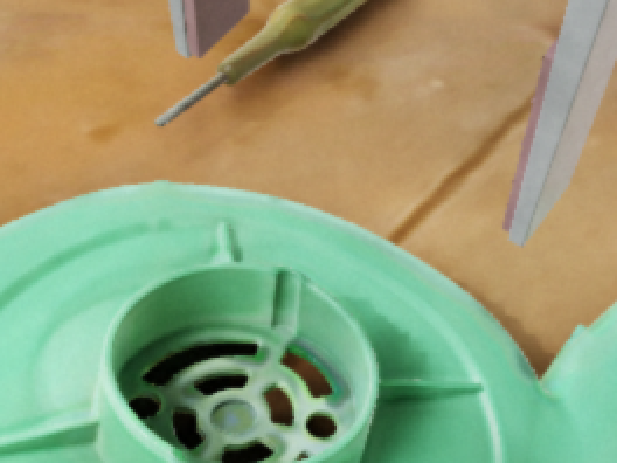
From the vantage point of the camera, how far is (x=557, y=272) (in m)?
0.363

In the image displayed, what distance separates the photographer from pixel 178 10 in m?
0.276

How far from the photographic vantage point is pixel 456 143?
1.305 ft

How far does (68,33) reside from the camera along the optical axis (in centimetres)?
40.3

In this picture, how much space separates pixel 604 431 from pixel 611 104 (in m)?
0.169

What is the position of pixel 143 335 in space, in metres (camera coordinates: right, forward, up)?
(-0.038, 0.284, -0.024)

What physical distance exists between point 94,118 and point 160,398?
12.5 centimetres

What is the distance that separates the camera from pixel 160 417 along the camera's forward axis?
275 millimetres

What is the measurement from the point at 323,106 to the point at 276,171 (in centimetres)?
3.8

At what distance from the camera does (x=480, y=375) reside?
0.975ft

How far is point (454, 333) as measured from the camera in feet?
1.004

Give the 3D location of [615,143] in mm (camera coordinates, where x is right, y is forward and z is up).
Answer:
(103, 413, 29)

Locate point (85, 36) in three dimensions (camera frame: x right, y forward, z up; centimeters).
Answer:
(-7.2, 40.4, 6.3)

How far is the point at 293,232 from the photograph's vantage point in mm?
323

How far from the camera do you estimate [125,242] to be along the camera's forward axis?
31.2cm
